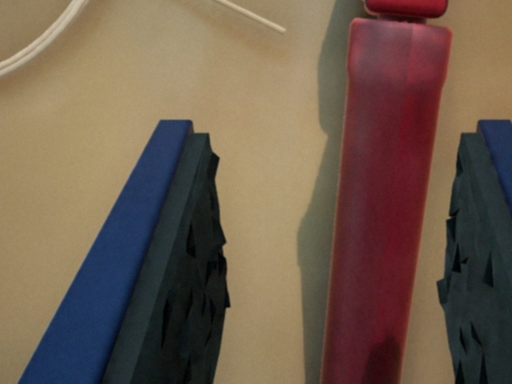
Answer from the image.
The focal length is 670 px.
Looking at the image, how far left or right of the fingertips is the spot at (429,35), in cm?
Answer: 1.3cm right
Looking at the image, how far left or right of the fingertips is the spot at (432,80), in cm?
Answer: 1.4cm right
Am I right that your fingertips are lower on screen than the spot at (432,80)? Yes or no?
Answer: yes
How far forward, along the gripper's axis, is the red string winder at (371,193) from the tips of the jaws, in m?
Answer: 0.015m
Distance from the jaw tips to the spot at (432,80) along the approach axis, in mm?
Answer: 21mm
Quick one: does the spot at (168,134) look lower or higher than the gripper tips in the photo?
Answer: higher
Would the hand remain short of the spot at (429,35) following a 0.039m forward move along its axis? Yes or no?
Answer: no
